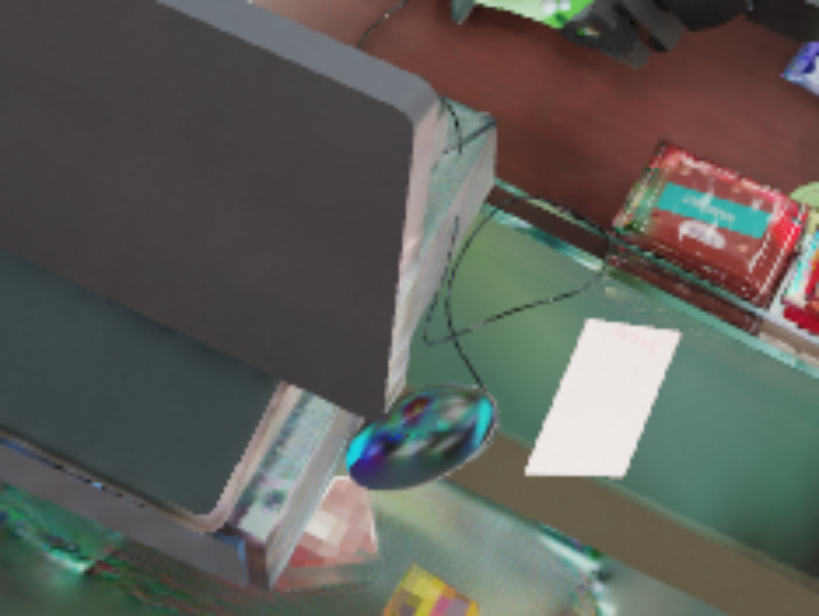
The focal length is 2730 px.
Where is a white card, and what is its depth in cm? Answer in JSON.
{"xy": [628, 369], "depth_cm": 211.7}
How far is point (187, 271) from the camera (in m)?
1.83
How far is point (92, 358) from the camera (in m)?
1.93
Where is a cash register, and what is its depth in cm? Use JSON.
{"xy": [267, 208], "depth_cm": 173.2}
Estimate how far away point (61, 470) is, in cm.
196.5
